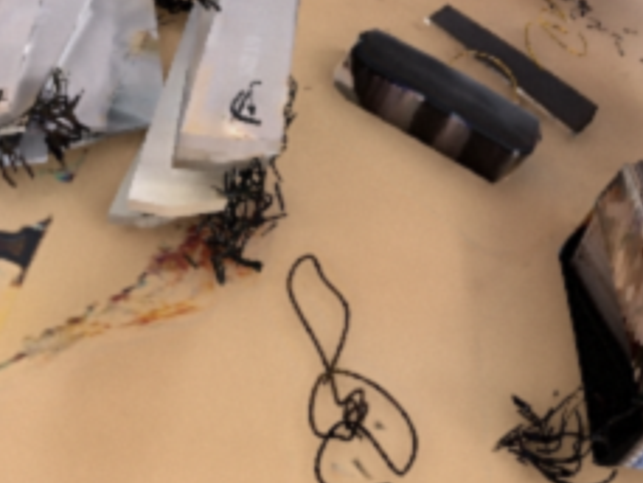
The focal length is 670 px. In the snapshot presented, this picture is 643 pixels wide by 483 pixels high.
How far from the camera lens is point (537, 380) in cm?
28.8

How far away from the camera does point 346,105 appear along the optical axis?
0.36m

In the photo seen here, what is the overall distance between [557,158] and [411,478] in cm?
22.6

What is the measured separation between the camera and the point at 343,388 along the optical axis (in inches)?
10.23

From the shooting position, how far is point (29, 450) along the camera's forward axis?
21.1 centimetres

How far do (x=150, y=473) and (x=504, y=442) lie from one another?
0.14 meters

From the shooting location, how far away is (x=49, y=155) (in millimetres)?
285

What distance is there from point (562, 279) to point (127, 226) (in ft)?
0.70

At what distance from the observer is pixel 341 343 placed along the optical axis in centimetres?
26.9

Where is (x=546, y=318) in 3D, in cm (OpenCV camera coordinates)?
(10.8, 3.7, 31.0)

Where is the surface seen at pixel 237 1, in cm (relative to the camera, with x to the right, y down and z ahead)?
(-3.7, -10.6, 28.3)

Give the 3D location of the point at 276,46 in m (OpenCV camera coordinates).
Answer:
(-0.018, -0.079, 0.265)

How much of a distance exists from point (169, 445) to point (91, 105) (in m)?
0.15

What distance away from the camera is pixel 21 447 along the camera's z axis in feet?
0.69

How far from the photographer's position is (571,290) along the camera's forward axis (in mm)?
320

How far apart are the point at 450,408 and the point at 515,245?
10.3cm

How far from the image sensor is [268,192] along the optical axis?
1.009ft
